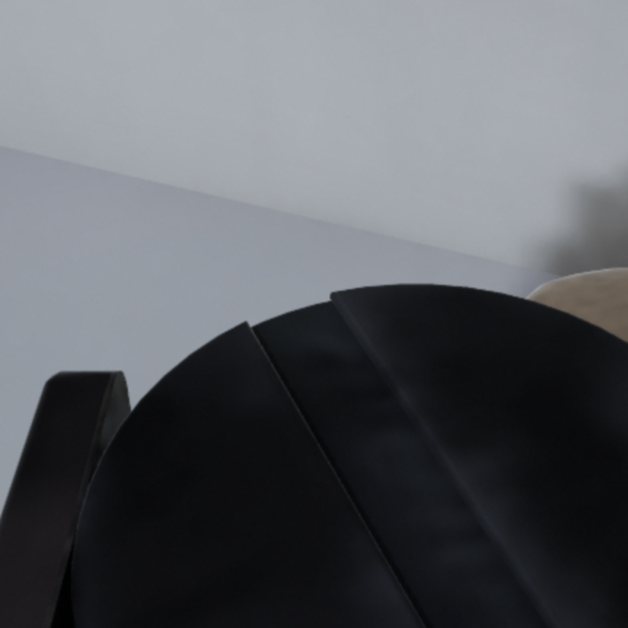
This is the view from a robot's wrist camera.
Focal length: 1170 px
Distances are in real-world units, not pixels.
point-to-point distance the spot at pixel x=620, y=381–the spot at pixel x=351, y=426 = 0.023m.
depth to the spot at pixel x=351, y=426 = 0.097m.
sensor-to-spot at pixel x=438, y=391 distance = 0.098m.
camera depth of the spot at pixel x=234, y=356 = 0.101m.
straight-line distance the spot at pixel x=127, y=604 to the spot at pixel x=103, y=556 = 0.005m.
